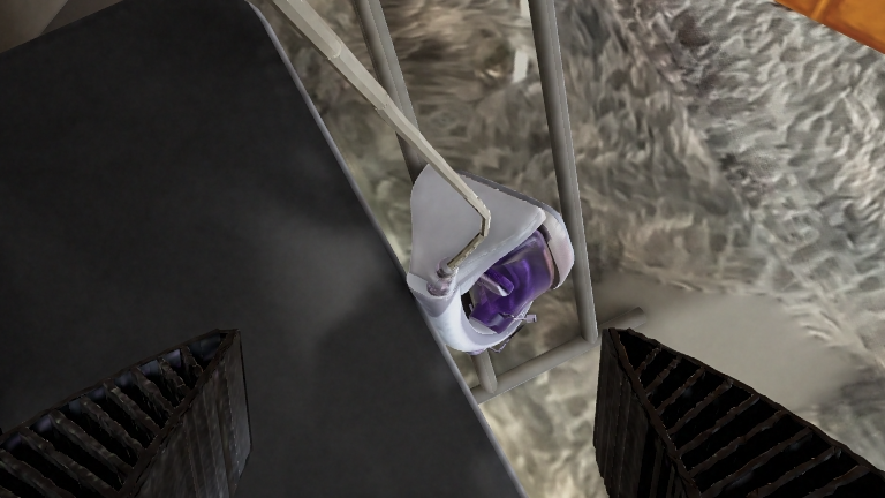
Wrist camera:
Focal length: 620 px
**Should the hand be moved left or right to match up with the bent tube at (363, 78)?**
To bring the tool in line with the bent tube at (363, 78), nudge it left.

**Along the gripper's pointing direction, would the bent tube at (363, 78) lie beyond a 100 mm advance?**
No.

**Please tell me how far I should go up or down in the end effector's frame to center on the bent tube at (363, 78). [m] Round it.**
The up/down move of the end effector in its own frame that lines it up with the bent tube at (363, 78) is 0.04 m up.

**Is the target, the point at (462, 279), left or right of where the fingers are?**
Relative to the end effector, the point at (462, 279) falls on the right.

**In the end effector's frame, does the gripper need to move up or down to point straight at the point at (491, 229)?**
In the gripper's own frame, pointing straight at the point at (491, 229) requires the gripper to move down.

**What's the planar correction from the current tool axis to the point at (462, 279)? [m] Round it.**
Aligning the claw with the point at (462, 279) in the gripper frame takes 0.02 m right and 0.13 m down.

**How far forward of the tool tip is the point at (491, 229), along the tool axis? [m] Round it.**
The approach-axis offset between the TCP and the point at (491, 229) is 0.32 m.

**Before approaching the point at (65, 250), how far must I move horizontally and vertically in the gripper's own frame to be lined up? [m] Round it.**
The in-plane displacement from the gripper axis to the point at (65, 250) amounts to 0.27 m left and 0.11 m down.

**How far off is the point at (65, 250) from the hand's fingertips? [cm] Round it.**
The point at (65, 250) is located 43 cm from the end effector's fingertips.

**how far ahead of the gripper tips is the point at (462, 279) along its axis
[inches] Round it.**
Along where the gripper points, the separation between its tips and the point at (462, 279) is 12 in.

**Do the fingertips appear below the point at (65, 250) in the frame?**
Yes.

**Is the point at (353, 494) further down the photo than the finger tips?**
Yes.

